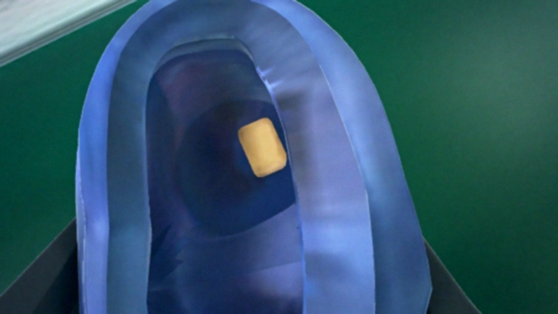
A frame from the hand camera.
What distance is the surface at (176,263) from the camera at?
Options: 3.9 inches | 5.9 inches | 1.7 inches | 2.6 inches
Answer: 5.9 inches
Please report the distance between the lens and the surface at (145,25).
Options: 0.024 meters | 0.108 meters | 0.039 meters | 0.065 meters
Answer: 0.108 meters
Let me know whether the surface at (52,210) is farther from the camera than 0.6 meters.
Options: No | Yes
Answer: No
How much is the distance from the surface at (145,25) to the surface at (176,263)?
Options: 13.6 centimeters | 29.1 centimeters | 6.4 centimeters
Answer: 6.4 centimeters
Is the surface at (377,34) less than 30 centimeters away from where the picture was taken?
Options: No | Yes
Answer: No
